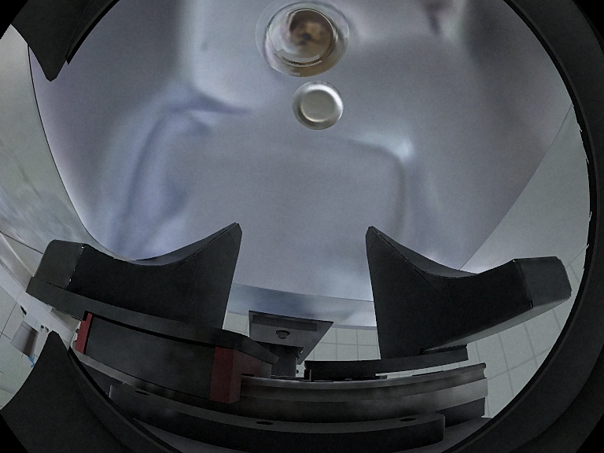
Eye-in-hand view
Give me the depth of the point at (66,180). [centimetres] 14.5 cm.
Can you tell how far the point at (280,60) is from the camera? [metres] 0.247 m.
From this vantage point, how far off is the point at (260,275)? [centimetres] 22.7 cm.
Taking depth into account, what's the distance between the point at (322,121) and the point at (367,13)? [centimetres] 15.1 cm.
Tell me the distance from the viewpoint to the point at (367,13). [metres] 0.196 m.
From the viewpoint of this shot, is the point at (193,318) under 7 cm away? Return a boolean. False
